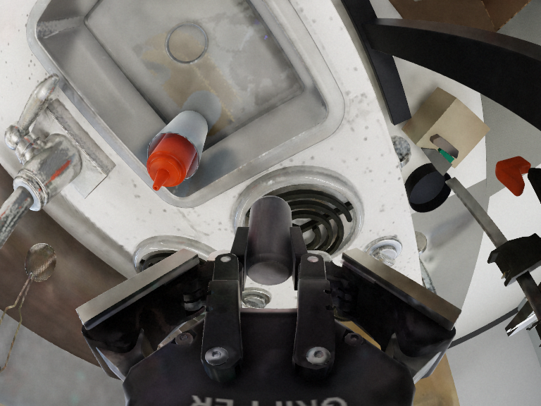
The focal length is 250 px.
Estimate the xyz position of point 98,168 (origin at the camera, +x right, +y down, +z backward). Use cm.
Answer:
(-15.0, -3.0, -18.7)

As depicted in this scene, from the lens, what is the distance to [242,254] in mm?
121

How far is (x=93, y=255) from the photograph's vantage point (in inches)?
11.50

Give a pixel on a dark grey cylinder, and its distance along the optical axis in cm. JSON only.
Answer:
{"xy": [266, 259], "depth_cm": 12.6}

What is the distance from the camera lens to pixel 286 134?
20.2 centimetres

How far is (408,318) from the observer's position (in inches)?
2.88

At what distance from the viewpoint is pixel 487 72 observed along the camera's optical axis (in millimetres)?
203

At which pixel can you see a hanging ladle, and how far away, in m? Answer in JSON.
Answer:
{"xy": [39, 253], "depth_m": 0.175}

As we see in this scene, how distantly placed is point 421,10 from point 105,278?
90.2 centimetres

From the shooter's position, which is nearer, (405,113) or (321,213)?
(321,213)

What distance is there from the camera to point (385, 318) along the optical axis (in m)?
0.084

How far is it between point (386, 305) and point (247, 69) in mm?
222

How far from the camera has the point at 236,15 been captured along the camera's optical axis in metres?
0.183

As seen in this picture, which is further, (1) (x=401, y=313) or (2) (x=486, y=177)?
(2) (x=486, y=177)

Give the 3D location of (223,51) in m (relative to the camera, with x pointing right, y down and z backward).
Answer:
(-0.043, -0.140, -0.206)

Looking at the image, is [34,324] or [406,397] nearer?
[406,397]

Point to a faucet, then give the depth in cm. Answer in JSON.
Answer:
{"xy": [10, 214], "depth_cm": 10.9}

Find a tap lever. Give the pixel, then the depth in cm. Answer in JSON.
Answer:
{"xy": [15, 133], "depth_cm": 12.4}

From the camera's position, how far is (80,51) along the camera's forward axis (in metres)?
0.160

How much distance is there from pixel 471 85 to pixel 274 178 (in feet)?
1.036

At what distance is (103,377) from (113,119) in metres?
0.281
